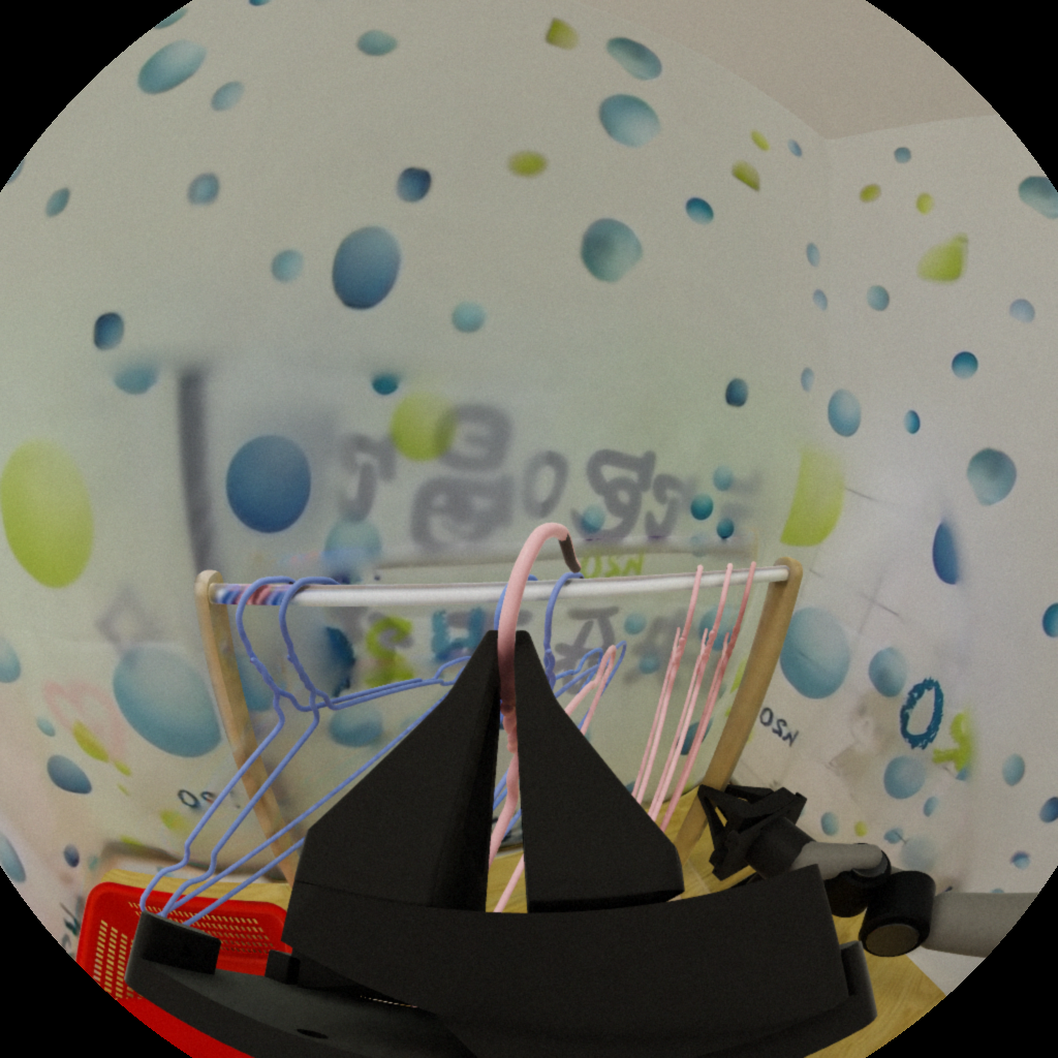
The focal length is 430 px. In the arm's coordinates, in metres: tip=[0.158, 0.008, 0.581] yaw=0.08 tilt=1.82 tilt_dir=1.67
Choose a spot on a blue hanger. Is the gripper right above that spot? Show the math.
Blue hanger: pixel (279, 692)
Spot straight below the gripper: (490, 993)
Error right in the picture ≈ -0.145 m
Error up in the picture ≈ 0.084 m
Picture right, in the arm's axes = (cos(yaw), sin(yaw)) = (cos(0.08), sin(0.08)) = (0.997, 0.080)
Picture up, in the arm's axes = (-sin(yaw), cos(yaw)) = (-0.080, 0.997)
Move = error right · picture right + error up · picture up = -0.145 · (0.997, 0.080) + 0.084 · (-0.080, 0.997) = (-0.151, 0.072) m
Goal = tip + move = (0.158, 0.008) + (-0.151, 0.072) = (0.007, 0.080) m
Length of the move = √((-0.151)² + 0.072²) = 0.167 m
Lined up (within 0.02 m)? 0.167 ≥ 0.02, so no
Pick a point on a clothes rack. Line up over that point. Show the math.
Clothes rack: pixel (773, 621)
Spot straight below the gripper: (490, 993)
Error right in the picture ≈ 0.219 m
Error up in the picture ≈ 0.180 m
Picture right, in the arm's axes = (cos(yaw), sin(yaw)) = (cos(0.08), sin(0.08)) = (0.997, 0.080)
Picture up, in the arm's axes = (-sin(yaw), cos(yaw)) = (-0.080, 0.997)
Move = error right · picture right + error up · picture up = 0.219 · (0.997, 0.080) + 0.180 · (-0.080, 0.997) = (0.204, 0.197) m
Goal = tip + move = (0.158, 0.008) + (0.204, 0.197) = (0.362, 0.205) m
Length of the move = √(0.204² + 0.197²) = 0.284 m
Lined up before the move (within 0.02 m)? 0.284 ≥ 0.02, so no
